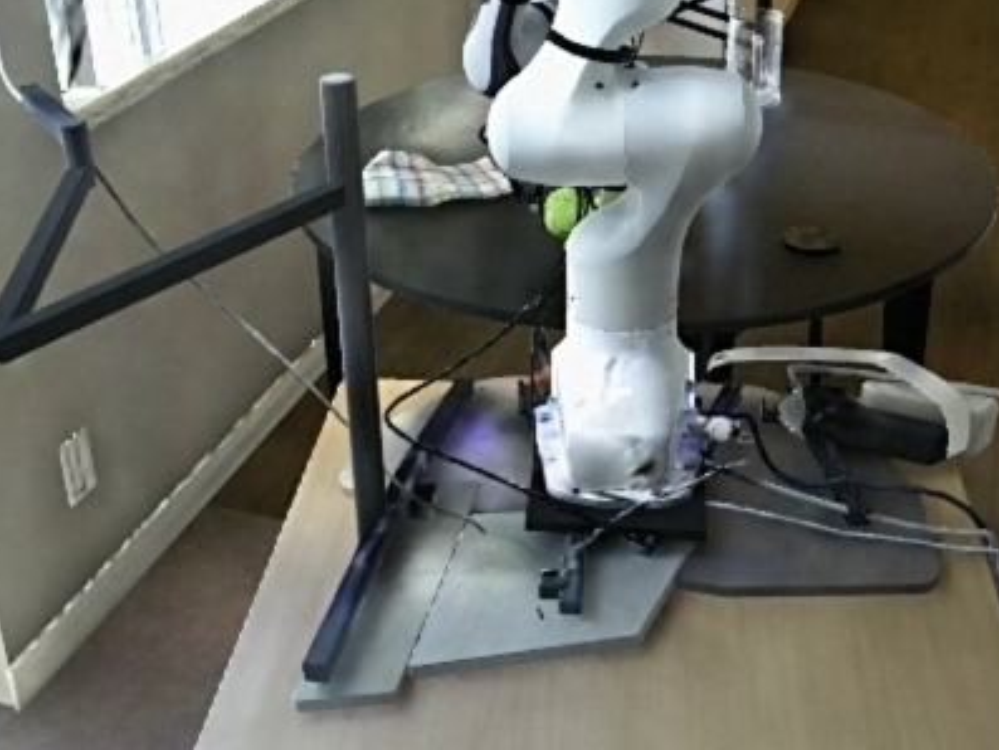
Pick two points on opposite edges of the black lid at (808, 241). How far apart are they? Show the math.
True size ≈ 7.7 cm
Opposite edges: (783, 241), (842, 241)
Apparent size = 842 - 783 = 59 px
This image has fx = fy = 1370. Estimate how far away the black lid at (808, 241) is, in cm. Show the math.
Distance from the camera = focal length · true size / apparent size = 1370 · 7.7 / 59 = 178.8 cm
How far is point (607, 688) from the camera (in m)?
1.163
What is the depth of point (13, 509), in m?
2.136
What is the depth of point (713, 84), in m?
1.260
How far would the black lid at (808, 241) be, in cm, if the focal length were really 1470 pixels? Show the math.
Distance from the camera = focal length · true size / apparent size = 1470 · 7.7 / 59 = 191.8 cm
